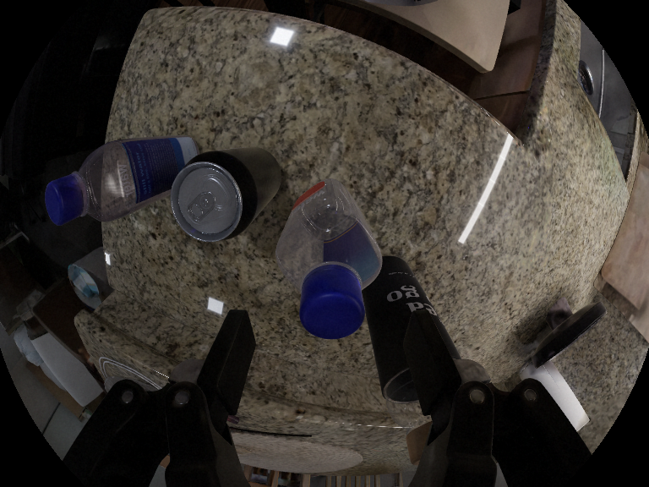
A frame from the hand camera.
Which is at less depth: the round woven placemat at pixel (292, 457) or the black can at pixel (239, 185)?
The black can sits closer.

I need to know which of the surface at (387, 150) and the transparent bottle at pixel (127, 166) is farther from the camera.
That would be the surface at (387, 150).

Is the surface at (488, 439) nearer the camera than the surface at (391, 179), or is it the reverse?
The surface at (488, 439) is nearer.

